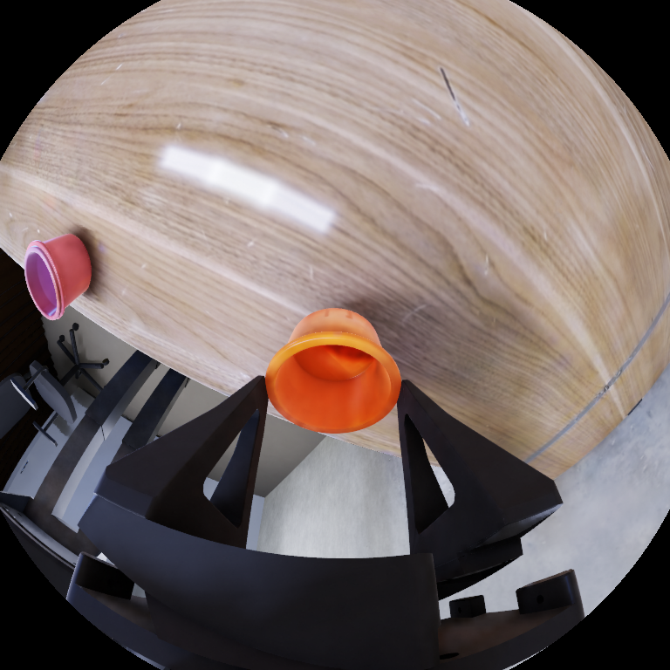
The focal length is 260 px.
lens-to-purple cup seen at (44,300) distance	12.2 cm.
the pink cup seen at (69,275) camera range	11.9 cm.
the spot at (76,472) depth (from camera)	24.3 cm.
